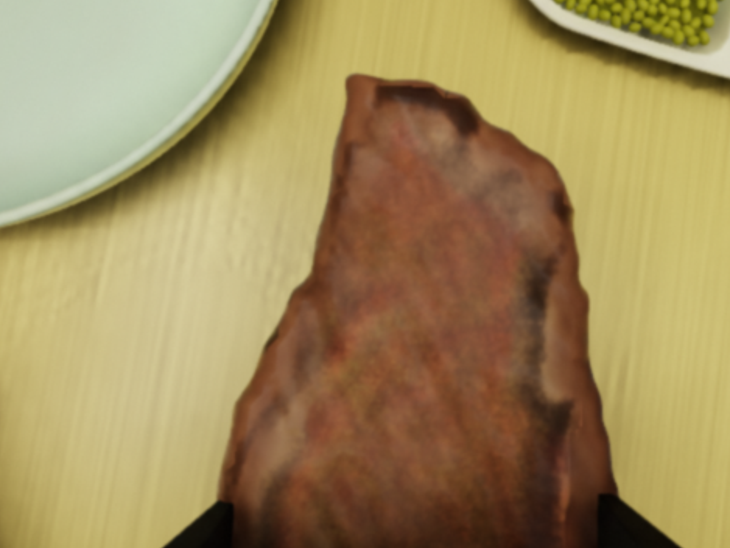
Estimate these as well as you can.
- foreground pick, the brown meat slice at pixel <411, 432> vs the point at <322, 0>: the brown meat slice at pixel <411, 432>
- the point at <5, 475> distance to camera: 20 cm
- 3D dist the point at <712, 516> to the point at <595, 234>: 10 cm
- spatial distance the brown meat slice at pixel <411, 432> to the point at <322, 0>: 16 cm
